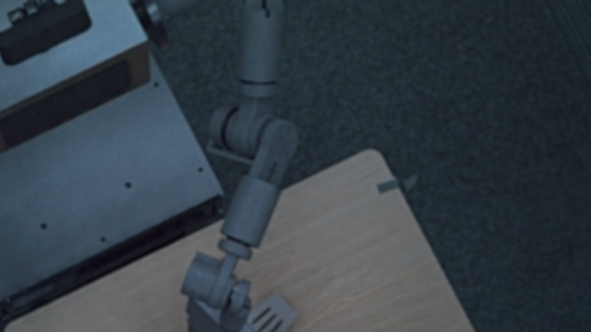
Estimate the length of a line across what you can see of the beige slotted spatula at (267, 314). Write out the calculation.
Real span ≈ 7.4 cm
Edges: (257, 304), (284, 331)
Apparent span = sqrt((284 - 257)^2 + (331 - 304)^2) = 38 px
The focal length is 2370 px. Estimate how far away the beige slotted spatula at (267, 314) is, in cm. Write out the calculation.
Distance = focal length * real span / apparent span = 2370 * 7.4 / 38 = 461.5 cm
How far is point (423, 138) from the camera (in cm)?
516.1
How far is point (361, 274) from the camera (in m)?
4.479
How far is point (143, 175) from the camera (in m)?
4.722
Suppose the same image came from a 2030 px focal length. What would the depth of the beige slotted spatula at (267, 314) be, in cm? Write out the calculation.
Distance = focal length * real span / apparent span = 2030 * 7.4 / 38 = 395.3 cm
